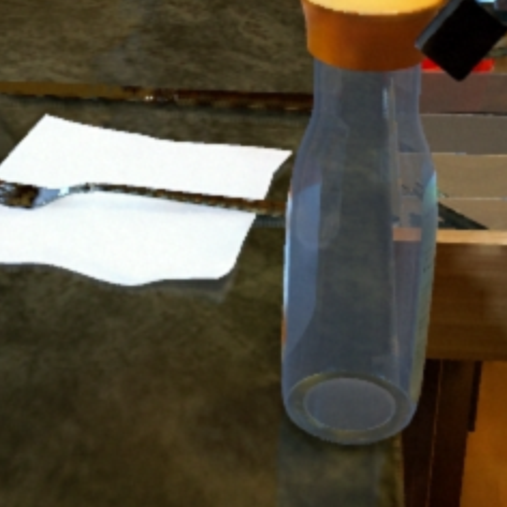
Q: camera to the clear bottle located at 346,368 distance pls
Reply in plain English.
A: The picture puts the clear bottle located at 346,368 at a depth of 63.5 cm.
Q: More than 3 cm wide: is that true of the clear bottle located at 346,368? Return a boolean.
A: True
